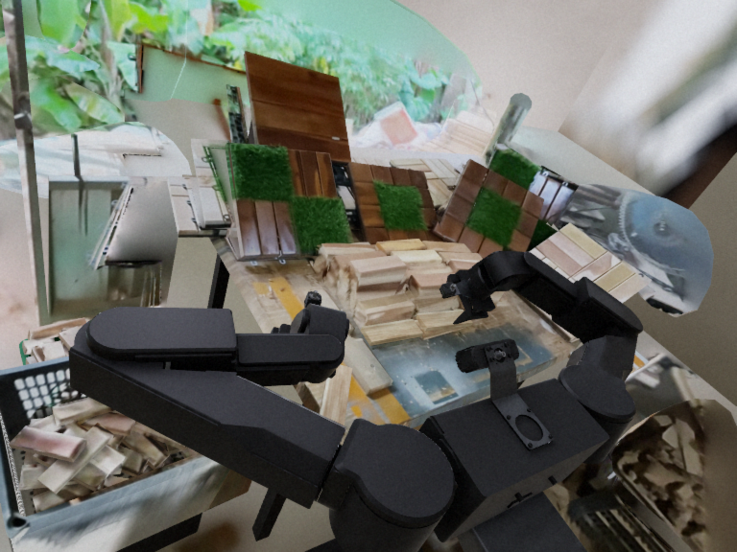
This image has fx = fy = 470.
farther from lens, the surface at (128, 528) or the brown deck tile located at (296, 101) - the brown deck tile located at (296, 101)
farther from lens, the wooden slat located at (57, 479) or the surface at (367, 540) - the wooden slat located at (57, 479)
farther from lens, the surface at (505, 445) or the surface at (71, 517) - the surface at (71, 517)
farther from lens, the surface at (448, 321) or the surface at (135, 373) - the surface at (448, 321)
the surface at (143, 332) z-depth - 55.5 cm
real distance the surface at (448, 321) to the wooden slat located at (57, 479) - 91.6 cm
